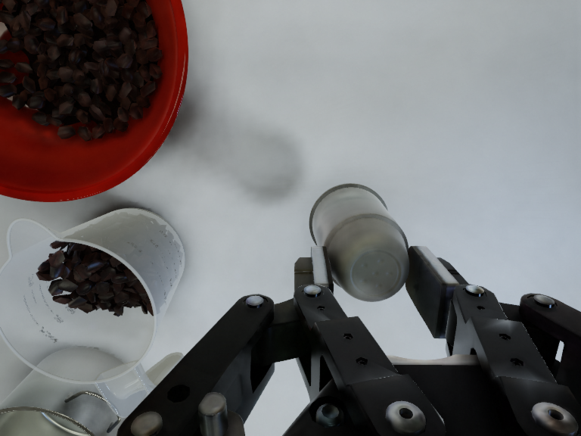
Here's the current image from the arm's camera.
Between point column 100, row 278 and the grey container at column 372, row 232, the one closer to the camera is the grey container at column 372, row 232.
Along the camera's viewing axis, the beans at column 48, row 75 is 9.0 in out.
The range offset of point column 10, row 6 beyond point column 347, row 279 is 2.6 in.
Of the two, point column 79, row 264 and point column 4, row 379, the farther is point column 4, row 379.
